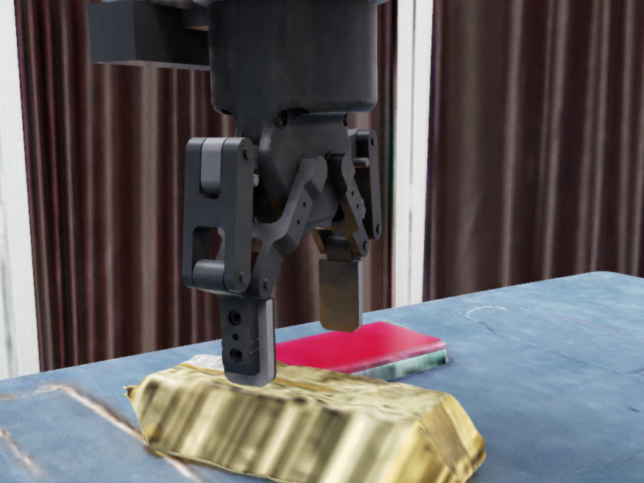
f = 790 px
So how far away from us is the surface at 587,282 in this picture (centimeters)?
The surface at 587,282 is at a depth of 77.6 cm.
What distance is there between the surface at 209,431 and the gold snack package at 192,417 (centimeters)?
Between the surface at 209,431 and the gold snack package at 192,417, the distance is 1.1 cm.
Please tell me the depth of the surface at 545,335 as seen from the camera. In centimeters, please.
The camera's distance to the surface at 545,335 comes out to 60.1 cm.
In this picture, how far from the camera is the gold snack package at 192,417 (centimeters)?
By my estimate, the gold snack package at 192,417 is 38.5 cm from the camera.
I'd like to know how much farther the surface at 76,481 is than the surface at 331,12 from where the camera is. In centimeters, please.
The depth gap between the surface at 331,12 and the farther surface at 76,481 is 5.5 cm.
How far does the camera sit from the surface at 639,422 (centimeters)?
The z-distance from the camera to the surface at 639,422 is 43.6 cm.
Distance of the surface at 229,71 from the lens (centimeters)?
Relative to the camera, the surface at 229,71 sits at a depth of 33.2 cm.
